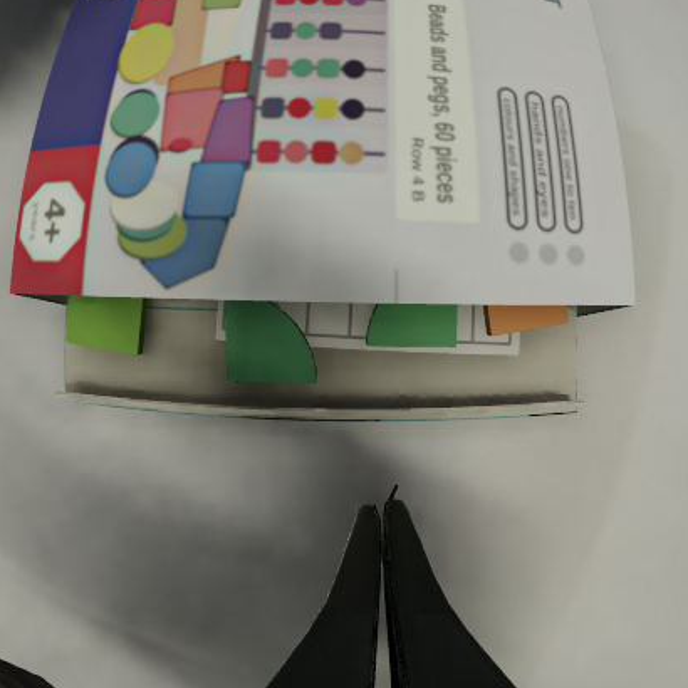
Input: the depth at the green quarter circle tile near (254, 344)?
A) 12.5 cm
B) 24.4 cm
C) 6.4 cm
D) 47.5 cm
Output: A
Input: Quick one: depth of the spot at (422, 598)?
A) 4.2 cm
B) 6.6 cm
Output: B
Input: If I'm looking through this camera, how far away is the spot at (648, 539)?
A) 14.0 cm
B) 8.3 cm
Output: A
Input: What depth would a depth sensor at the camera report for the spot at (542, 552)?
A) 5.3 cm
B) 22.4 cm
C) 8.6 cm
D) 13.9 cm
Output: D
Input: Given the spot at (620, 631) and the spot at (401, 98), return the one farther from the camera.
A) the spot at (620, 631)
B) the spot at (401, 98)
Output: A
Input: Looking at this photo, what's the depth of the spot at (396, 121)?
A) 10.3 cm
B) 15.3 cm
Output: A
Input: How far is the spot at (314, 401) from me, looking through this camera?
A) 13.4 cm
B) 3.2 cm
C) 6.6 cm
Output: A
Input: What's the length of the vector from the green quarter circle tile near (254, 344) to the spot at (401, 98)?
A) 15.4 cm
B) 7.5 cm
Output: B
